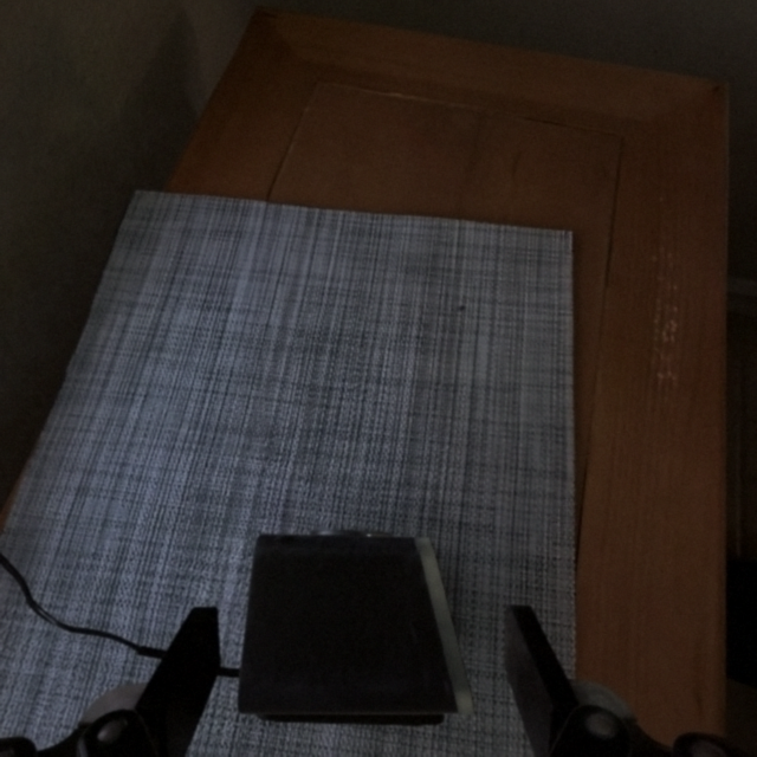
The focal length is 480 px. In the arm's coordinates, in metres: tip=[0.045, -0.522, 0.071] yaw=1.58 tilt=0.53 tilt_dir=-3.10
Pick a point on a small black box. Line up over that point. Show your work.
Small black box: at (343, 652)
Spot straight below the gripper: (366, 600)
Offset right in the image ≈ -0.008 m
Offset up in the image ≈ -0.017 m
Image right, in the arm's axes = (cos(yaw), sin(yaw)) = (cos(1.58), sin(1.58)) = (-0.009, 1.000)
Image up, in the arm's axes = (-sin(yaw), cos(yaw)) = (-1.000, -0.009)
Move = offset right × image right + offset up × image up = -0.008 × (-0.009, 1.000) + (-0.017) × (-1.000, -0.009) = (0.017, -0.008) m
Target = tip + move = (0.045, -0.522) + (0.017, -0.008) = (0.062, -0.530) m
Distance to move = √(0.017² + (-0.008)²) = 0.019 m
Lined up already (within 0.02 m)? 0.019 < 0.02, so yes
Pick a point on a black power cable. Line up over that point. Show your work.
Black power cable: at (20, 580)
Spot straight below the gripper: (366, 600)
Offset right in the image ≈ -0.176 m
Offset up in the image ≈ 0.004 m
Image right, in the arm's axes = (cos(yaw), sin(yaw)) = (cos(1.58), sin(1.58)) = (-0.009, 1.000)
Image up, in the arm's axes = (-sin(yaw), cos(yaw)) = (-1.000, -0.009)
Move = offset right × image right + offset up × image up = -0.176 × (-0.009, 1.000) + 0.004 × (-1.000, -0.009) = (-0.002, -0.176) m
Target = tip + move = (0.045, -0.522) + (-0.002, -0.176) = (0.043, -0.698) m
Distance to move = √((-0.002)² + (-0.176)²) = 0.176 m
Lined up already (within 0.02 m)? 0.176 ≥ 0.02, so no
